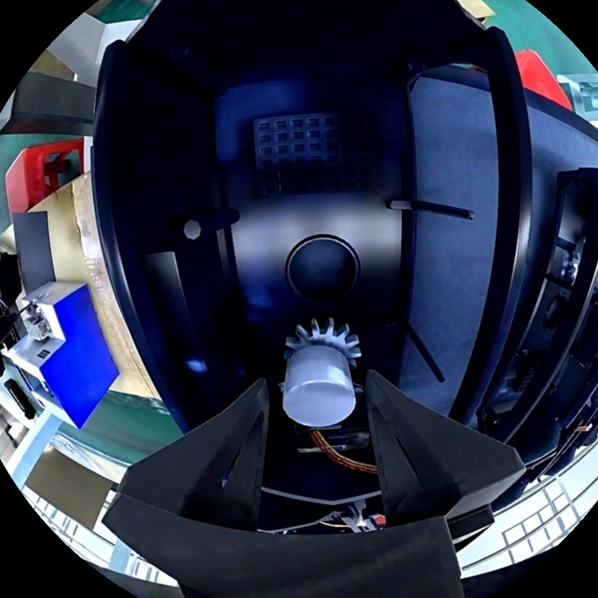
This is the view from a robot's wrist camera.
Query: For the dark grey mat at (38, 261) and the black fan housing at (199, 227), which is farther from the camera?
Result: The dark grey mat is further.
Query: How far is pixel (85, 226) from me, looking through this camera?
Result: Looks like 24 centimetres.
Query: In this picture, how far from the camera is pixel (439, 293)?
Result: About 12 centimetres from the camera.
Query: i need the depth for pixel (465, 85)
Result: 7 centimetres.
Query: Depth to pixel (194, 417), please.
Result: That's 8 centimetres.
Query: What's the distance to pixel (507, 285) from the camera position?
Result: Roughly 5 centimetres from the viewpoint.
